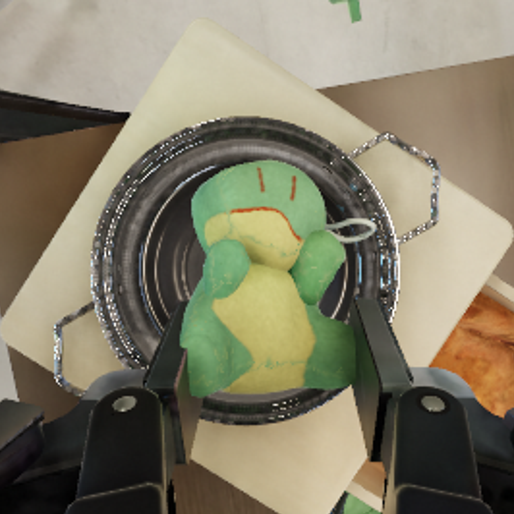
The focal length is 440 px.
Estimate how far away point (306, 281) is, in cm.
11.6
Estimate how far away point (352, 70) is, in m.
0.974
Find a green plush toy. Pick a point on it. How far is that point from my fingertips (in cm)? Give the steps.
Where the fingertips would meet: pixel (278, 327), depth ≈ 12.4 cm
Green plush toy: pixel (242, 288), depth ≈ 10.9 cm
Forward = object depth - fingertip depth = 10.9 - 12.4 = -1.5 cm
Right of the fingertips ≈ -0.9 cm
Down from the fingertips ≈ -1.1 cm
Straight-line distance = sqrt(forward^2 + right^2 + down^2) = sqrt((-1.5)^2 + (-0.9)^2 + (-1.1)^2) = 2.1 cm
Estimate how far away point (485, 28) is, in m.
0.980
